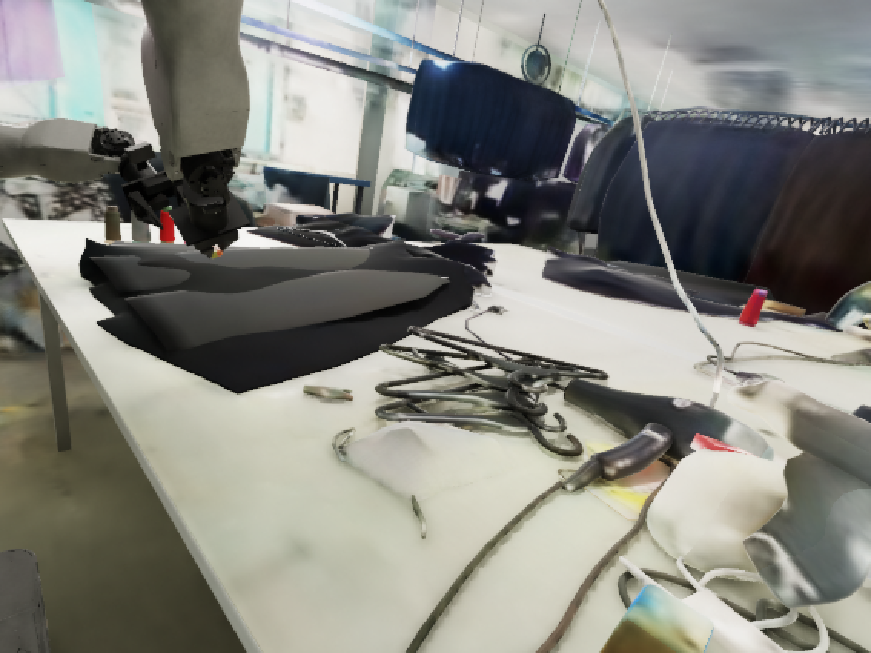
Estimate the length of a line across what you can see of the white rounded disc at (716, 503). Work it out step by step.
Real span ≈ 13.2 cm
Endpoints: (693, 568), (737, 447)
Span in the image = sqrt((737 - 693)^2 + (568 - 447)^2) = 129 px
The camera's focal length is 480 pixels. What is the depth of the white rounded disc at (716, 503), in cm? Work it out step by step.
Depth = focal length * real span / span in the image = 480 * 13.2 / 129 = 49.1 cm
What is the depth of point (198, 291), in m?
0.96
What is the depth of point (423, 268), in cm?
128.9
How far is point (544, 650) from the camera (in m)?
0.36
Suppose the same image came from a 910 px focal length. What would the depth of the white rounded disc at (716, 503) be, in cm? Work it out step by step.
Depth = focal length * real span / span in the image = 910 * 13.2 / 129 = 93.1 cm
